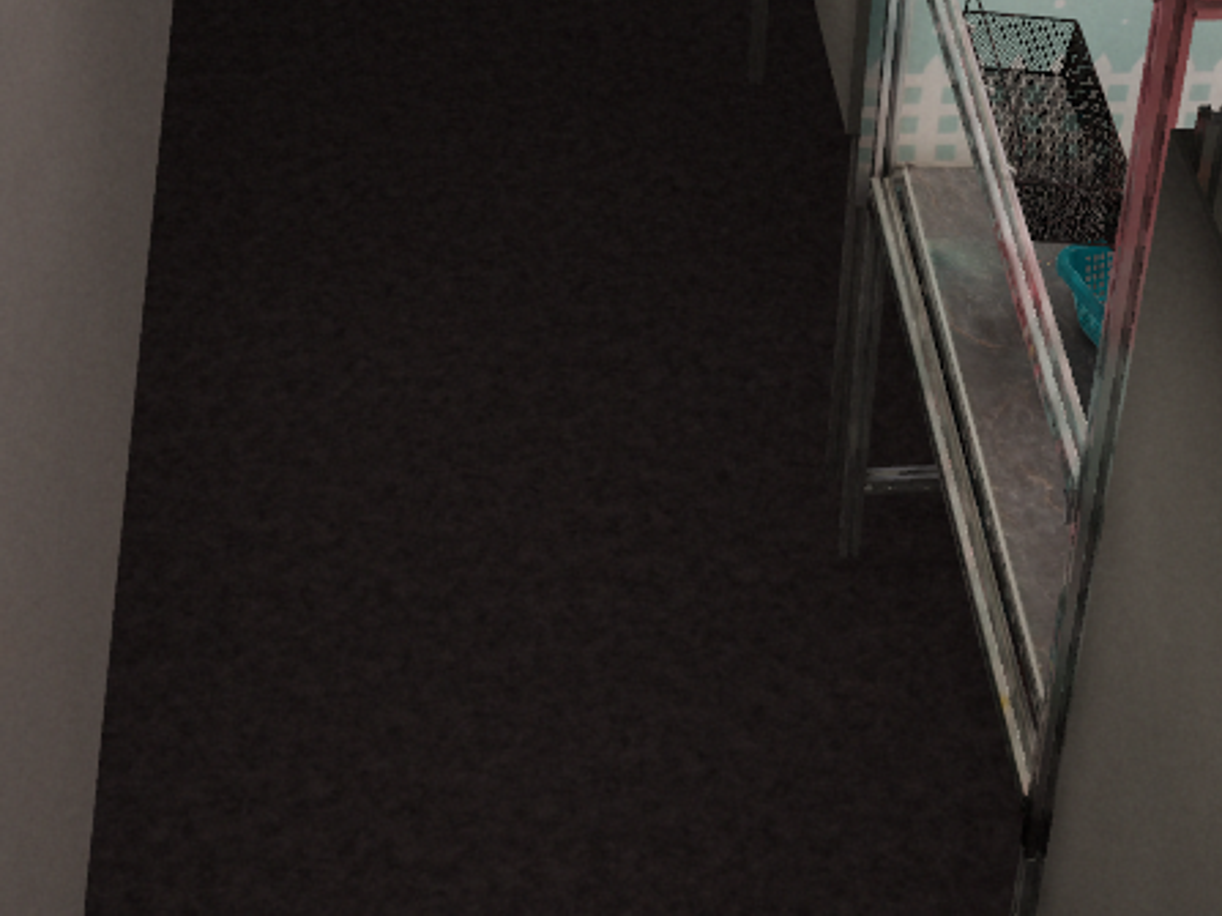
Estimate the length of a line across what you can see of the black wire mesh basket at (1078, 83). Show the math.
Actual size: about 13.6 cm
Edge pixels: (998, 130), (1104, 96)
Apparent size = sqrt((1104 - 998)^2 + (130 - 96)^2) = 111 px
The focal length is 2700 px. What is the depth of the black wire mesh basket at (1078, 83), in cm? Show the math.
Depth = focal length * actual size / apparent size = 2700 * 13.6 / 111 = 330.8 cm
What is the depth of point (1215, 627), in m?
2.156
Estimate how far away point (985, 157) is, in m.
3.078
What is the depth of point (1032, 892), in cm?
301.9
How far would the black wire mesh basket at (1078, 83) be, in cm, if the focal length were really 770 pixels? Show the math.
Depth = focal length * actual size / apparent size = 770 * 13.6 / 111 = 94.3 cm
